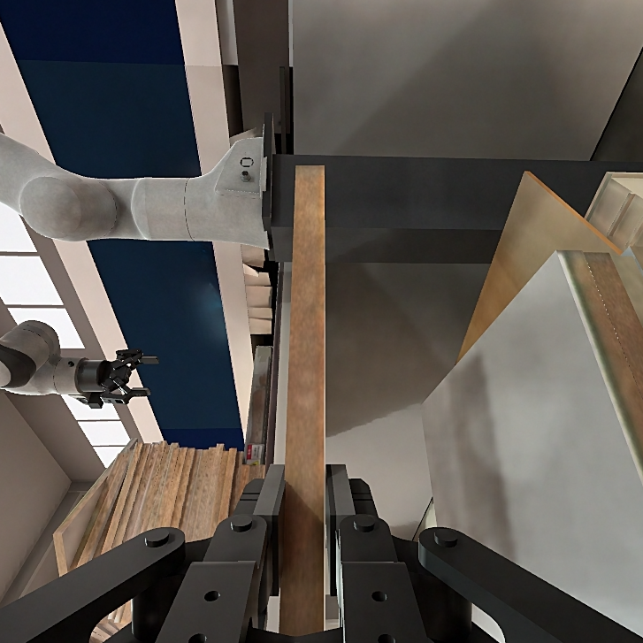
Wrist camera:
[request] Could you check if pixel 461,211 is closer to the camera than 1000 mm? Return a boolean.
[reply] true
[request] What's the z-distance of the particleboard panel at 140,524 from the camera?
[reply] roughly 637 mm
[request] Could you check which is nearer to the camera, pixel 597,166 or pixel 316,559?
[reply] pixel 316,559
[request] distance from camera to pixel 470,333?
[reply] roughly 514 mm
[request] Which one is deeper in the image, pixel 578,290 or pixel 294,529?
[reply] pixel 578,290
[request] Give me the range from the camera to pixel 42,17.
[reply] roughly 922 mm
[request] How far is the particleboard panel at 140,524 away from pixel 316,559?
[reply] roughly 644 mm
